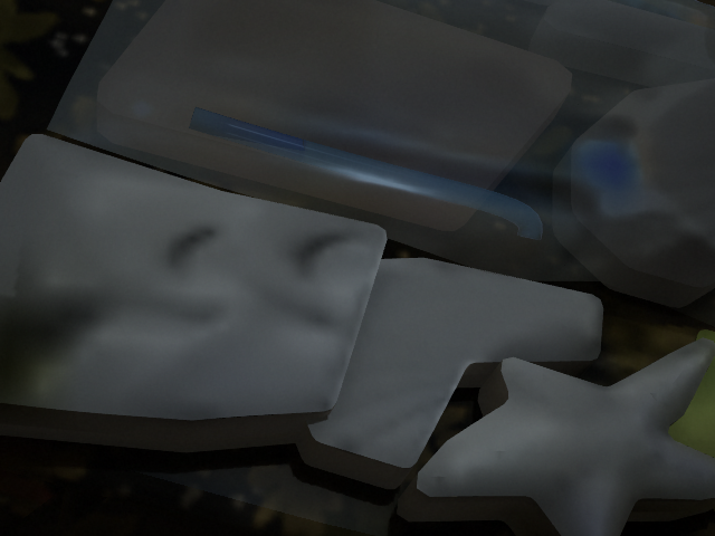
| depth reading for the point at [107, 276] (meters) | 0.280 |
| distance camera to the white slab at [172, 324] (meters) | 0.279 |
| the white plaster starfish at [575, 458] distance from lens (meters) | 0.282 |
